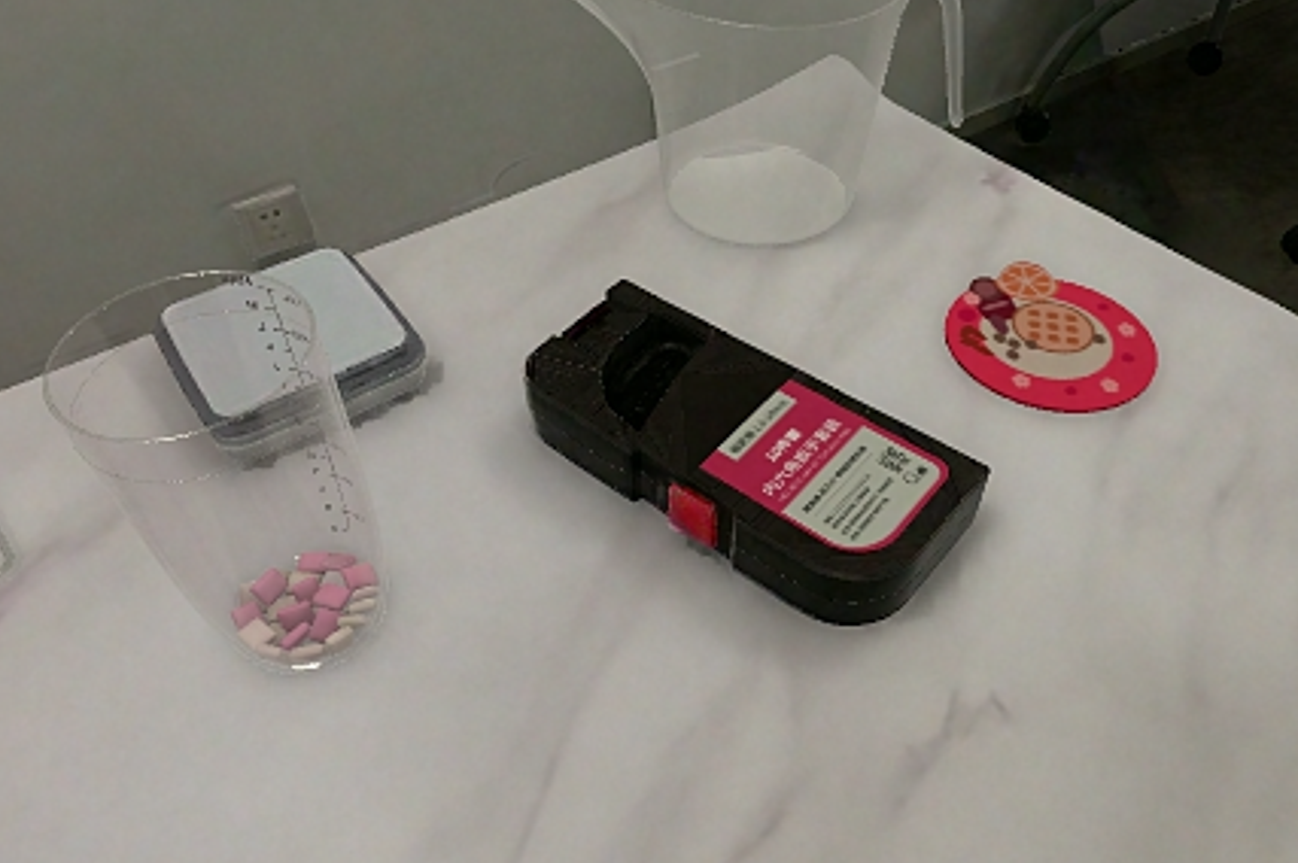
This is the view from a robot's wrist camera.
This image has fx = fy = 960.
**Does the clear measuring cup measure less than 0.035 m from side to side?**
No.

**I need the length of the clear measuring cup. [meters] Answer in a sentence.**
It measures roughly 0.161 m.

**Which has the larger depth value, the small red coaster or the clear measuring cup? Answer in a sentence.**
The small red coaster is the farther one.

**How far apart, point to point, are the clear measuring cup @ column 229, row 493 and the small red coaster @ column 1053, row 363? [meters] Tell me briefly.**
Roughly 0.423 m in a straight line.

